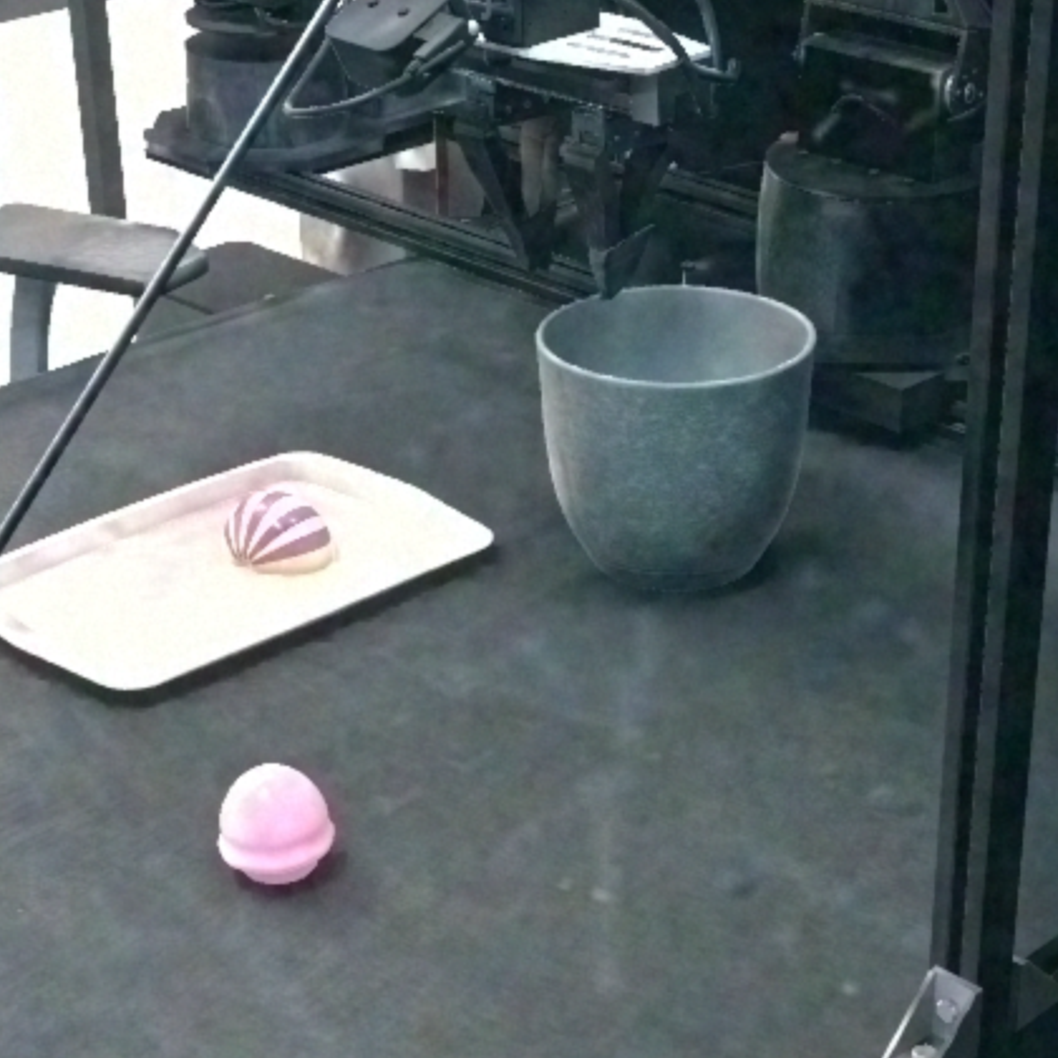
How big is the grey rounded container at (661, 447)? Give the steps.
True size ~ 11.4 cm
Opposite edges: (547, 438), (803, 438)
Apparent size = 803 - 547 = 256 px
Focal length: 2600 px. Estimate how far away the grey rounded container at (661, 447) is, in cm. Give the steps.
Distance from the camera = focal length * true size / apparent size = 2600 * 11.4 / 256 = 115.8 cm
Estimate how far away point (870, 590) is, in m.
1.18
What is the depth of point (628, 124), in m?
1.12
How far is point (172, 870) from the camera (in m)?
0.98
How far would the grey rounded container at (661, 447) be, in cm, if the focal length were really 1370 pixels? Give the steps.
Distance from the camera = focal length * true size / apparent size = 1370 * 11.4 / 256 = 61.0 cm
